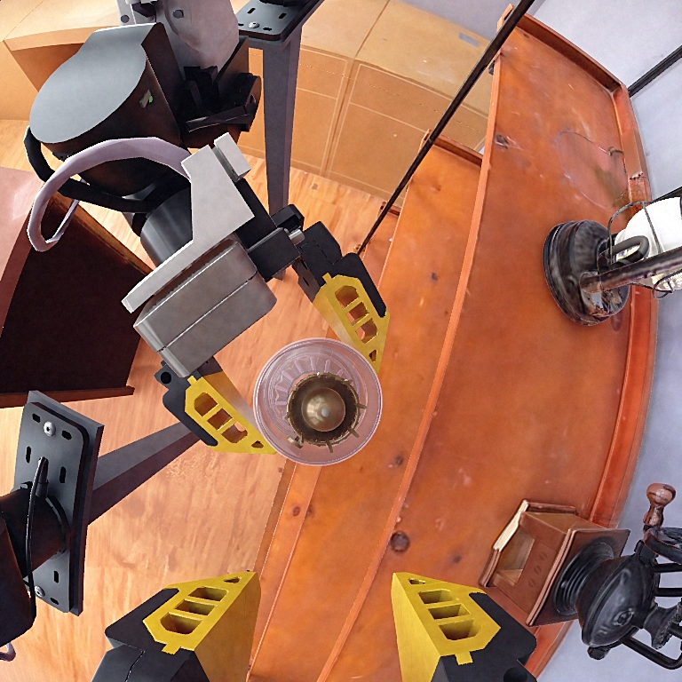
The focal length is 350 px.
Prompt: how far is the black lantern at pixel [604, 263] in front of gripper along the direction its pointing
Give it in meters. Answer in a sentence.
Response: The approach depth from the fingertips to the black lantern at pixel [604, 263] is about 0.135 meters.

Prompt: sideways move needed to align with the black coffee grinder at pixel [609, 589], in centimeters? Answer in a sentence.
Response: Centering the tool tip on the black coffee grinder at pixel [609, 589] calls for a sideways translation of 18.4 centimeters right.

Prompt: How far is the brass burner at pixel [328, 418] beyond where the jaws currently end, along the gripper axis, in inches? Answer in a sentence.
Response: Along the gripper's pointing direction, the brass burner at pixel [328, 418] lies ahead of the fingertips by 1.2 inches.

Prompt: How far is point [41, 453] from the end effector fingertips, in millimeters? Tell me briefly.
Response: Point [41, 453] sits 254 millimeters from the gripper's fingertips.

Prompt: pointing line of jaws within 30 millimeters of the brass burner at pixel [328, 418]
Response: No

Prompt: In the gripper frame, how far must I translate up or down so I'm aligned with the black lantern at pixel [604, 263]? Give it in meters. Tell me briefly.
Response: Go 0.148 meters up.

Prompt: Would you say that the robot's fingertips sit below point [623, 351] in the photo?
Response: Yes.

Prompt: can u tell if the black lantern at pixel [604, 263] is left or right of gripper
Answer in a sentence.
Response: For alignment with the black lantern at pixel [604, 263], the direction of travel is right.

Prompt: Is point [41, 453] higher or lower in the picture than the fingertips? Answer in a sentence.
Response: Point [41, 453] is higher in the picture.

